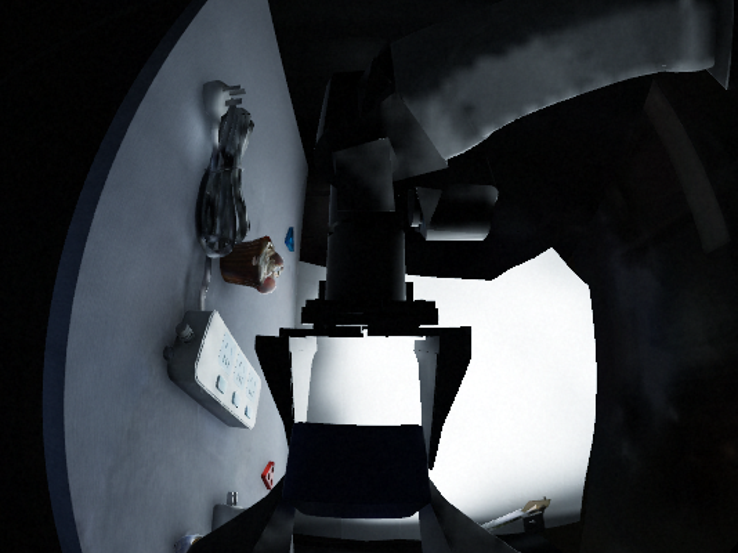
1. Which way, and how far, should the hand shift sideways to be centered on the power strip at (220, 391)?
left 131 mm
2. How far sideways must you move the gripper to be aligned with the cupcake at (235, 266)?
left 140 mm
3. How much higher or lower than the tool line is the cupcake at (235, 266), as seen by the wrist camera?
up 119 mm
4. How far does the power strip at (220, 391) lie from the point of view of this shot?
259 mm
